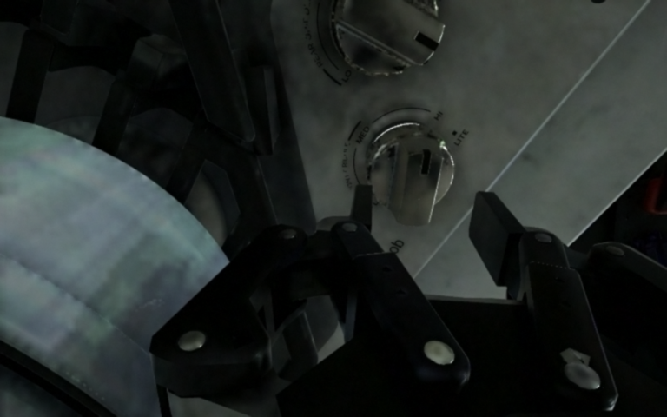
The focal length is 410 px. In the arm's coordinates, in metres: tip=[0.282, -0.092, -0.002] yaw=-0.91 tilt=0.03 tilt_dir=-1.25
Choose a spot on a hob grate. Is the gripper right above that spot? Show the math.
Hob grate: pixel (153, 62)
Spot straight below the gripper: (418, 199)
Offset right in the image: about -0.111 m
Offset up in the image: about 0.052 m
Image right, in the arm's axes = (cos(yaw), sin(yaw)) = (cos(-0.91), sin(-0.91)) = (0.614, -0.790)
Image up, in the arm's axes = (-sin(yaw), cos(yaw)) = (0.790, 0.614)
Move = offset right * image right + offset up * image up = -0.111 * (0.614, -0.790) + 0.052 * (0.790, 0.614) = (-0.027, 0.120) m
Target = tip + move = (0.282, -0.092) + (-0.027, 0.120) = (0.255, 0.028) m
Length of the move = sqrt((-0.027)^2 + 0.120^2) = 0.123 m
Lined up (within 0.02 m)? 0.123 >= 0.02, so no
